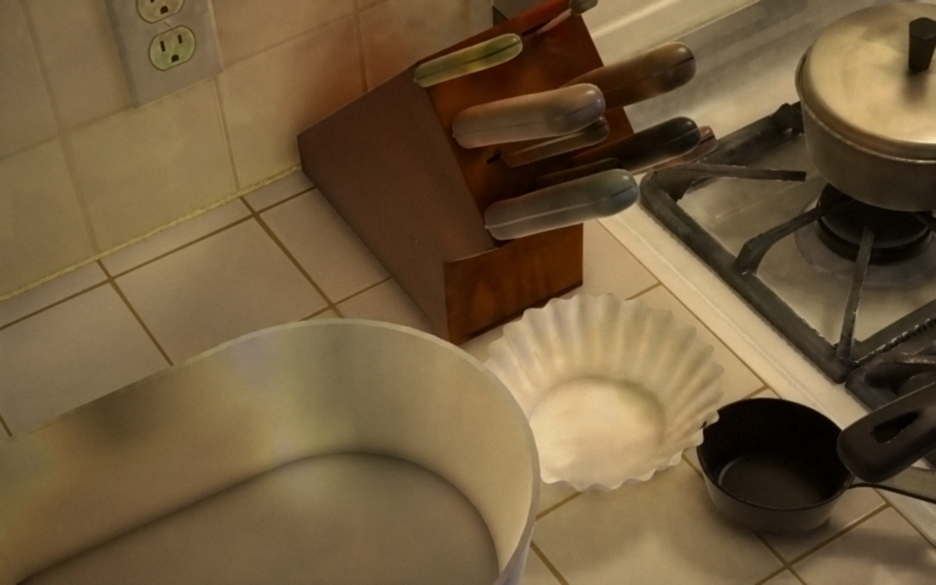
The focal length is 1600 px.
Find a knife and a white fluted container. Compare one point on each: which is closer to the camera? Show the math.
Knife: pixel (685, 136), depth ~ 80.2 cm
White fluted container: pixel (625, 393), depth ~ 101.2 cm
Comparison: 80.2 < 101.2
Answer: knife
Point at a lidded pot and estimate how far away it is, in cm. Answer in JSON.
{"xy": [828, 155], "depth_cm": 108.8}
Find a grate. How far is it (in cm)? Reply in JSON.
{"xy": [665, 197], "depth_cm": 114.4}
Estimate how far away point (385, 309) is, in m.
1.073
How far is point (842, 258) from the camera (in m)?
1.131
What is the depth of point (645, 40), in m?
1.085
